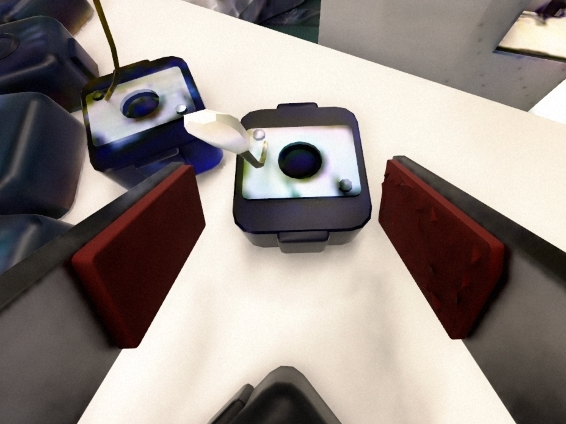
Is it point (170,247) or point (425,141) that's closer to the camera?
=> point (170,247)
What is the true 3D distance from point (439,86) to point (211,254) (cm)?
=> about 14.4 cm
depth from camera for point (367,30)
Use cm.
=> about 18.1 cm
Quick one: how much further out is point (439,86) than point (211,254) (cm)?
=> about 2.5 cm
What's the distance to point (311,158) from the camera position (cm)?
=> about 8.7 cm
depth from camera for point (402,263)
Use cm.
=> about 9.6 cm
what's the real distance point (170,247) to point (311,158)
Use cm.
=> about 5.3 cm
